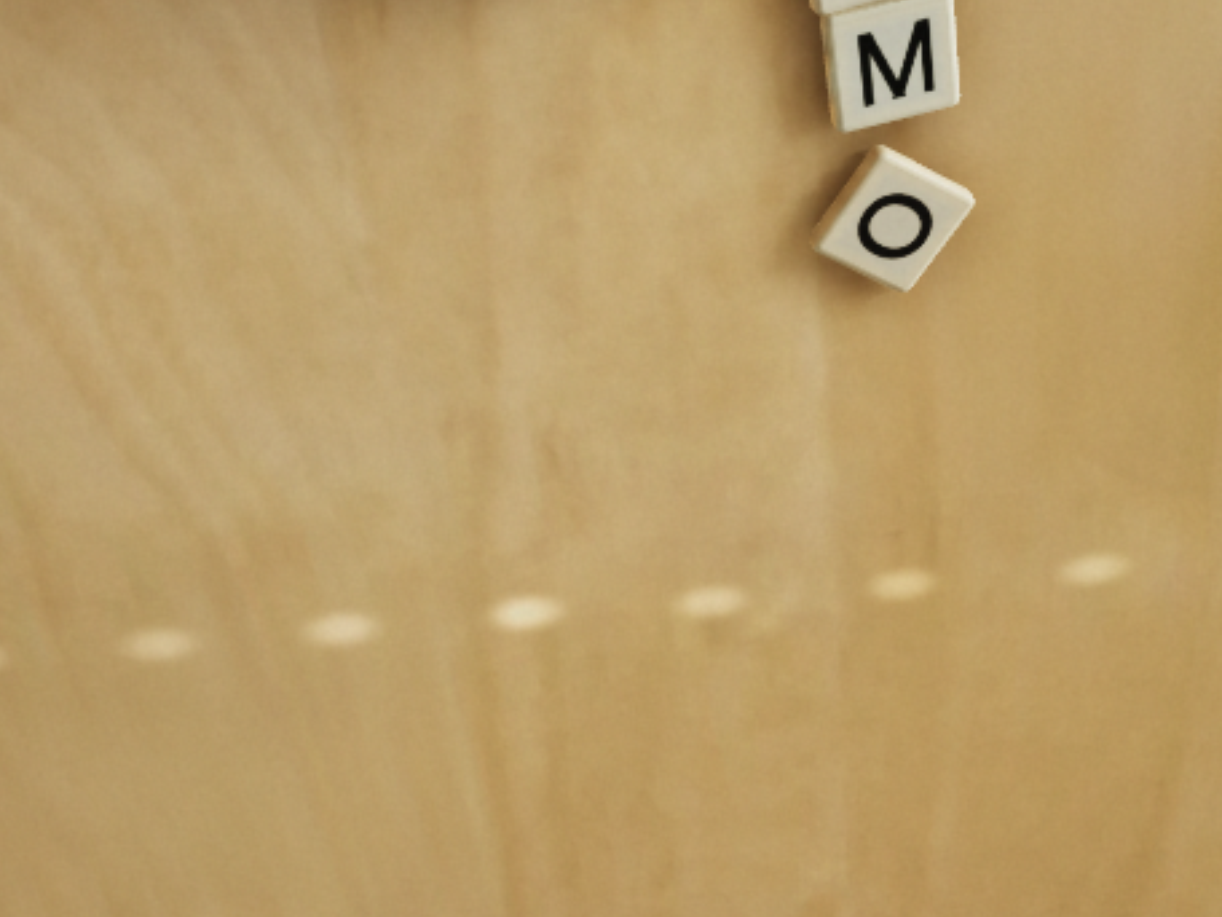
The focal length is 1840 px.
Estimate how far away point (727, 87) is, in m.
0.276
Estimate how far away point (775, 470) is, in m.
0.316
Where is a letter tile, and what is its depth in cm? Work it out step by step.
Pixel: (909, 205)
Opposite edges: (855, 270), (928, 169)
Apparent size = √((928 - 855)² + (270 - 169)²) = 125 px
Actual size ≈ 1.9 cm
Distance = focal length × actual size / apparent size = 1840 × 1.9 / 125 = 28.0 cm
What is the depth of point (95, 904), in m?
0.369
